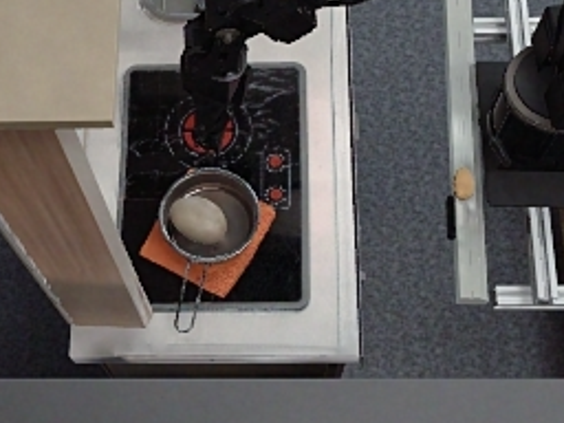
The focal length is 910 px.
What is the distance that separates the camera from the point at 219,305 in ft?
2.908

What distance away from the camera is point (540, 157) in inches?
35.85

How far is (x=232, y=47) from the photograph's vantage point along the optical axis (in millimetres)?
735

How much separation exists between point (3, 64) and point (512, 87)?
20.82 inches

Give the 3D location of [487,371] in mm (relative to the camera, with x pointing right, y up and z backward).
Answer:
(344, -268, -1519)

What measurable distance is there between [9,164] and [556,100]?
1.650 ft

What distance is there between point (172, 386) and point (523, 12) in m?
0.635

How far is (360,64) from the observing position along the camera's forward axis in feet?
5.752

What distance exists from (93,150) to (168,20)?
0.566 feet

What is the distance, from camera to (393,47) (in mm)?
1769

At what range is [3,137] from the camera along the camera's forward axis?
0.527m

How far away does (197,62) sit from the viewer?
2.466 feet

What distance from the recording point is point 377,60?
1.757 meters

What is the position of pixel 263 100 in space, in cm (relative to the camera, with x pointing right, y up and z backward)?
(-2.1, 11.7, -97.9)
